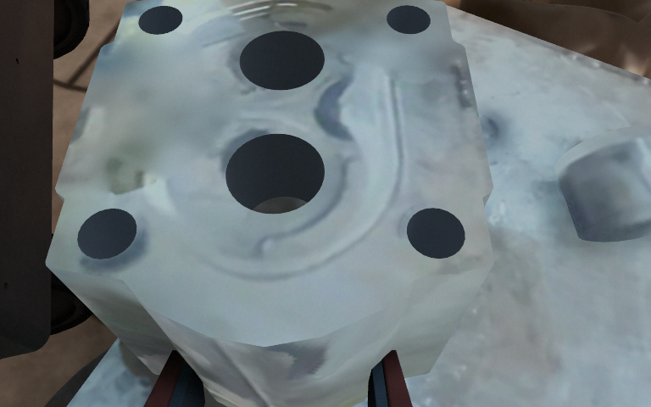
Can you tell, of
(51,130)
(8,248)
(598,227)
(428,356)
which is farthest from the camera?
(51,130)

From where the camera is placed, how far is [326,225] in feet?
0.383

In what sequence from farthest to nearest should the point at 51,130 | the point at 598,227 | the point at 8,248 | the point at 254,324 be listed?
the point at 51,130
the point at 8,248
the point at 598,227
the point at 254,324

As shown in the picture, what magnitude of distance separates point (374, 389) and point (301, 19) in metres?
0.103

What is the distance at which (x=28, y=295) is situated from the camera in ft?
1.073

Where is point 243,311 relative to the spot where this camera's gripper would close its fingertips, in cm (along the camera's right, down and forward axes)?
(-0.5, -2.8, -5.0)

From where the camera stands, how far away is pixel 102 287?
11.6 centimetres

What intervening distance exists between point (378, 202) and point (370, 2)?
70 millimetres

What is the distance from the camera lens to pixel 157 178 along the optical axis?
0.124 metres

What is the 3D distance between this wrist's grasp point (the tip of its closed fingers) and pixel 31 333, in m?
0.240

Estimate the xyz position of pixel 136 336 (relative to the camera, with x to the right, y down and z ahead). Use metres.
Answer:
(-0.051, 0.036, 0.144)

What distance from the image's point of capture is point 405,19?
161 millimetres

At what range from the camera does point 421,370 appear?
17.5 centimetres

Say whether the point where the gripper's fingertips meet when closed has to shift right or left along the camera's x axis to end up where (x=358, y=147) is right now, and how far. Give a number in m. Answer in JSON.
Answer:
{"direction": "right", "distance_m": 0.019}

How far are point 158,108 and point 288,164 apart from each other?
3.6 centimetres

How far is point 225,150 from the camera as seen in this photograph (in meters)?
0.128

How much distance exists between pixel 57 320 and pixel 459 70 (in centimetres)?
49.8

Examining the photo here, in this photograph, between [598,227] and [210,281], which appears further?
[598,227]

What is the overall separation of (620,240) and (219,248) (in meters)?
0.194

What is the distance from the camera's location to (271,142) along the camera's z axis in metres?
0.134

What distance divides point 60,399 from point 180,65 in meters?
0.424

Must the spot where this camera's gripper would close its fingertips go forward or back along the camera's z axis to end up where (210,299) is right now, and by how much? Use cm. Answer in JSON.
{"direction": "back", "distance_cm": 4.9}

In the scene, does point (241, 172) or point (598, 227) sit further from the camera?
point (598, 227)

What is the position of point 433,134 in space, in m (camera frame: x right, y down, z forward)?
(0.026, -0.017, 0.131)

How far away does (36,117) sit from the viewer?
392 mm

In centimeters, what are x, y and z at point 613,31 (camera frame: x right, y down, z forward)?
(30.4, -18.1, 56.6)

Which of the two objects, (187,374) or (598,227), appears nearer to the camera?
(187,374)
